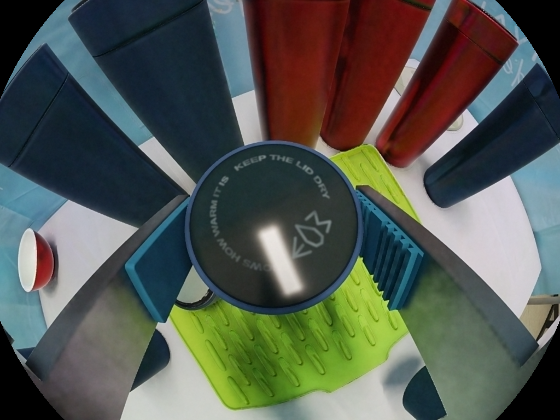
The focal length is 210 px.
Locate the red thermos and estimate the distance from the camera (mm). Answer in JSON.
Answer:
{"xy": [435, 97], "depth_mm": 127}

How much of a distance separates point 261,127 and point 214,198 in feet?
0.45

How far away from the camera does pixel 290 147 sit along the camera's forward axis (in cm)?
7.6

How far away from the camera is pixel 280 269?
6.3 centimetres

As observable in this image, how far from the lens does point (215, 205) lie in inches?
2.72

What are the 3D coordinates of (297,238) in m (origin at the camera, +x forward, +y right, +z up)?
(0.065, 0.006, -0.009)

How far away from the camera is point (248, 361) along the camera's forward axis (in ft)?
0.57

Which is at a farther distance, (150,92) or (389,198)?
(389,198)

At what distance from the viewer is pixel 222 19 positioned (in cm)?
17.0

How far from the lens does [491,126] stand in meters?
0.11

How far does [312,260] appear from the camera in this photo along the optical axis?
6.3 cm

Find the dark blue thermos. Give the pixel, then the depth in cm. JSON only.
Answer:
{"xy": [146, 77], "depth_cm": 6.5}

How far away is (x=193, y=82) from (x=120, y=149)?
0.07 metres

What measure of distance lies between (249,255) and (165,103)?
0.278ft

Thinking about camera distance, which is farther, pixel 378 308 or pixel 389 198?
pixel 389 198

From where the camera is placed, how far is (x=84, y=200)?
0.09 m

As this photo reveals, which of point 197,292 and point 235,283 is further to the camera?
point 197,292

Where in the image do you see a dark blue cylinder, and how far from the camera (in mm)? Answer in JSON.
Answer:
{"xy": [285, 194], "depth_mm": 70}

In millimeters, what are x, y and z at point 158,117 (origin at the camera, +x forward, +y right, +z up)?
(91, -65, 50)

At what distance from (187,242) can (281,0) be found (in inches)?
4.48
